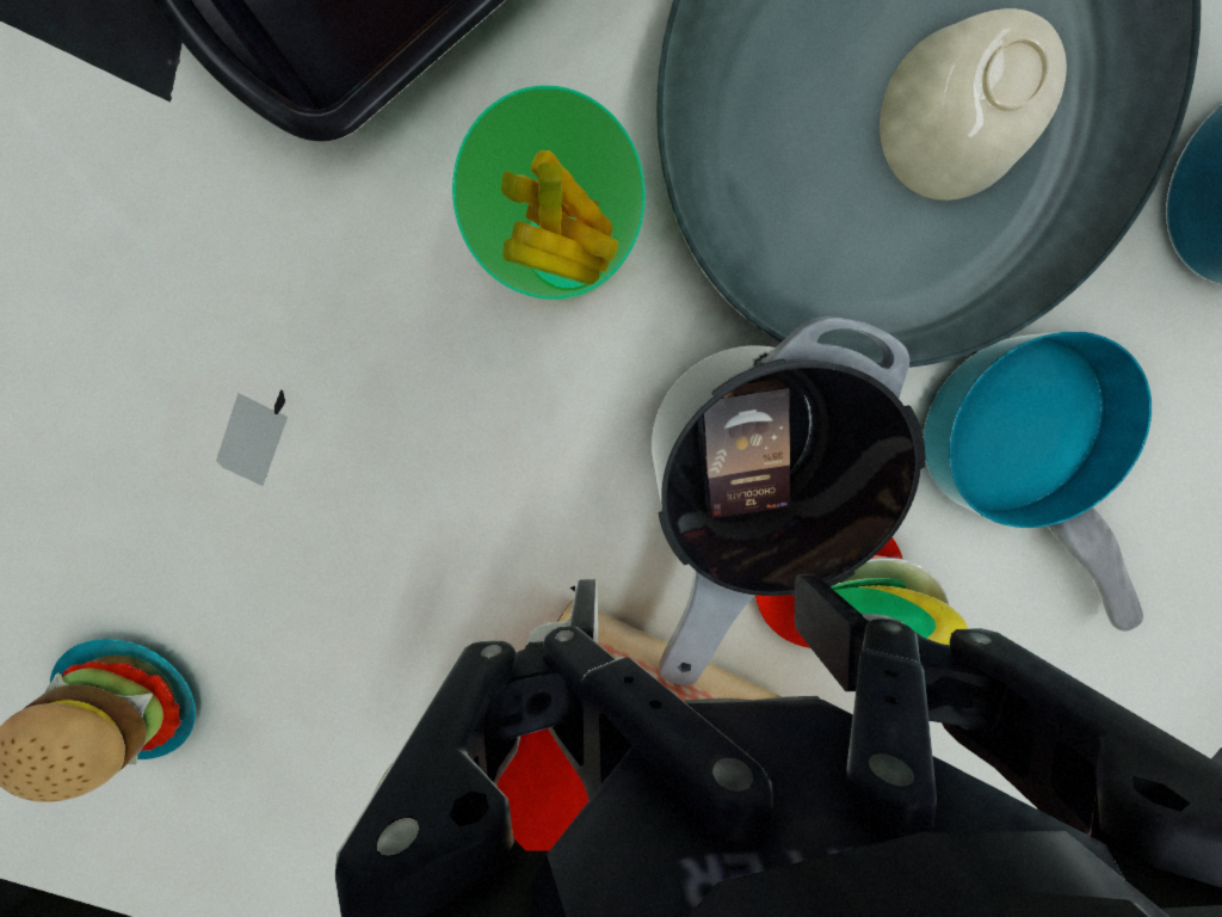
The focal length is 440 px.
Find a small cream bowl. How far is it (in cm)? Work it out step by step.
Location: (929, 140)
Opposite edges: (916, 44), (1024, 152)
Apparent size = √((1024 - 916)² + (152 - 44)²) = 153 px
Real size ≈ 7.7 cm
Depth = focal length · real size / apparent size = 440 · 7.7 / 153 = 22.1 cm
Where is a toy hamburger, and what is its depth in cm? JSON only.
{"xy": [68, 752], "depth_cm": 25.9}
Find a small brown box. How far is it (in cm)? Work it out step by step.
Location: (727, 434)
Opposite edges: (699, 449), (789, 447)
Apparent size = √((789 - 699)² + (449 - 447)²) = 90 px
Real size ≈ 5.0 cm
Depth = focal length · real size / apparent size = 440 · 5.0 / 90 = 24.4 cm
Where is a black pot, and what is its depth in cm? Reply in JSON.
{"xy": [829, 413], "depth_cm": 25.7}
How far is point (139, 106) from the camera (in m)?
0.241
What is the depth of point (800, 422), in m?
0.267
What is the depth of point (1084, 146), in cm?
23.5
